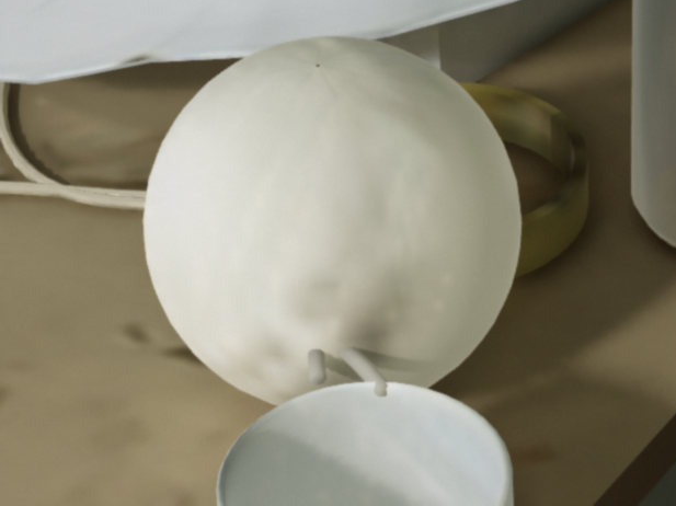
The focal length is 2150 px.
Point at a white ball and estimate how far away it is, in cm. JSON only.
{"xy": [279, 200], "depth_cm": 52.0}
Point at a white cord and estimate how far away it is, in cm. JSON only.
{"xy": [55, 188], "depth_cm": 67.0}
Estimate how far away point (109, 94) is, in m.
0.72
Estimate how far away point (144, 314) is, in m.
0.62
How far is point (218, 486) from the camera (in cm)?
49.1
